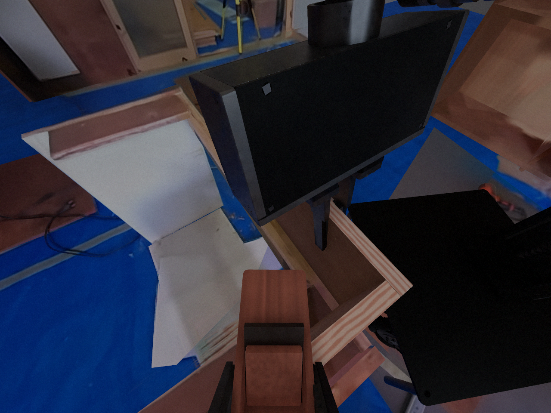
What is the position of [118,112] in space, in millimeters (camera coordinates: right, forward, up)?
(-387, 523, 233)

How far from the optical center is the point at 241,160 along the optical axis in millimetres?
96

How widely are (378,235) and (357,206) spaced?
4.34 inches

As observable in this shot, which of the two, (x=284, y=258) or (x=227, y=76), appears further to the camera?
(x=284, y=258)

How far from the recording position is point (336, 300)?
292mm

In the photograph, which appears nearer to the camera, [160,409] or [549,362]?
[160,409]

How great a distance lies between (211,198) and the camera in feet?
3.276

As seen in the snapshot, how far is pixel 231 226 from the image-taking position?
1.004m

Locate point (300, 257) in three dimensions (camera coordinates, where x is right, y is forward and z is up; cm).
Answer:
(3.8, 32.8, -7.8)

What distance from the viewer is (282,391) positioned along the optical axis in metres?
0.107

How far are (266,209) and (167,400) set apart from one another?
0.273 meters

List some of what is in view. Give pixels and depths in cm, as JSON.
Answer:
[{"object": "wooden structure", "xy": [148, 170], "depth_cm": 70.1}, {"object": "reddish wooden block", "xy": [261, 331], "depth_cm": 10.6}, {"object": "white sheet", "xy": [185, 275], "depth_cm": 86.8}, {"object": "black power cord", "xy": [122, 247], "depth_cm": 95.2}]

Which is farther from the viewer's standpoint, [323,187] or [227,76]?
[323,187]

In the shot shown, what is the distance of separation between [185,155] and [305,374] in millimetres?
766

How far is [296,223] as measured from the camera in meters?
0.284

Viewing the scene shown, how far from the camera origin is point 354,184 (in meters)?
0.185

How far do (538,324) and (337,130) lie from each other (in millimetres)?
796

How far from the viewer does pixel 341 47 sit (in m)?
0.098
